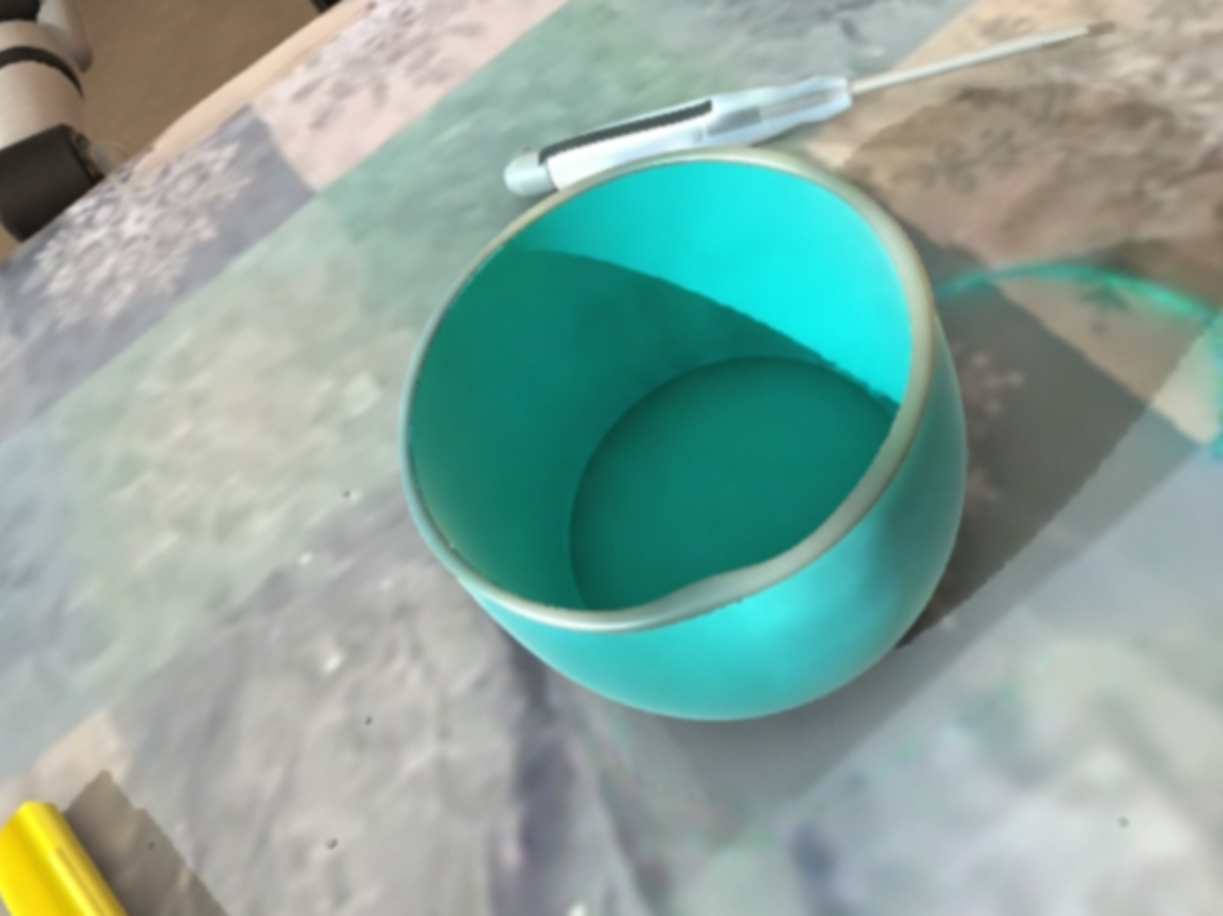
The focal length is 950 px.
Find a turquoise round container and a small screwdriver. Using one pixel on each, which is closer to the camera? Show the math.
Turquoise round container: pixel (651, 411), depth ~ 17.8 cm
Small screwdriver: pixel (687, 121), depth ~ 20.3 cm
Compare the depths: 17.8 < 20.3
Closer to the camera: turquoise round container
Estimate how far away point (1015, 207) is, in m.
0.177
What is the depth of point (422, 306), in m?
0.221
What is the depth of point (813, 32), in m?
0.221
